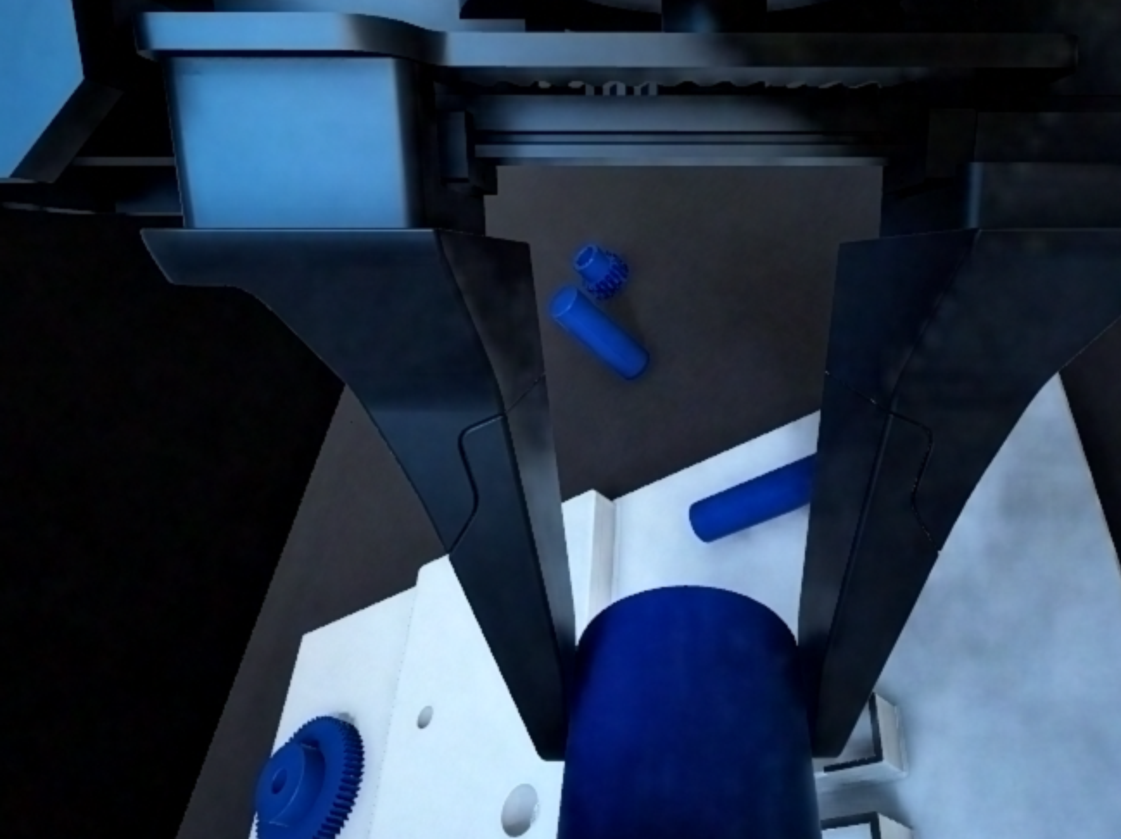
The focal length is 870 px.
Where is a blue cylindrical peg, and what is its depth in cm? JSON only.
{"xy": [633, 361], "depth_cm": 38.4}
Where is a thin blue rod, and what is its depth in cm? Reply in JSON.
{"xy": [767, 489], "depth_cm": 28.1}
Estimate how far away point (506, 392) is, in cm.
10.0
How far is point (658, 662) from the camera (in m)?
0.111
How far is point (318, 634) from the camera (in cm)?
45.2
